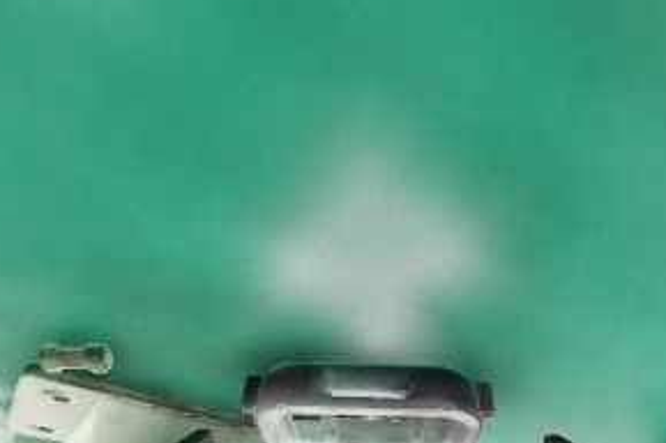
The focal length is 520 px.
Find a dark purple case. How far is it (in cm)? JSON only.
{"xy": [402, 425], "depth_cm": 10.9}
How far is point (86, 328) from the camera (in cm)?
9.6
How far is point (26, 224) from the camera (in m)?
0.073
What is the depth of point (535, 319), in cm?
9.2
